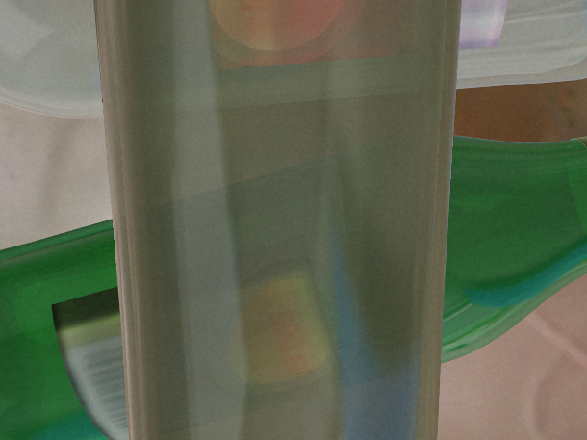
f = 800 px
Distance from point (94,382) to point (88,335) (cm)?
It's about 1.3 centimeters.
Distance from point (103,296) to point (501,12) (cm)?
It's about 12.8 centimeters.
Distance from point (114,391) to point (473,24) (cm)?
It's about 13.6 centimeters.
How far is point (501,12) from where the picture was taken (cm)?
Depth: 19.1 centimeters.
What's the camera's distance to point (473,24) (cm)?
Maybe 19.2 centimeters.
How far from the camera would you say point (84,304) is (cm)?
Point (84,304) sits about 22.2 centimeters away.
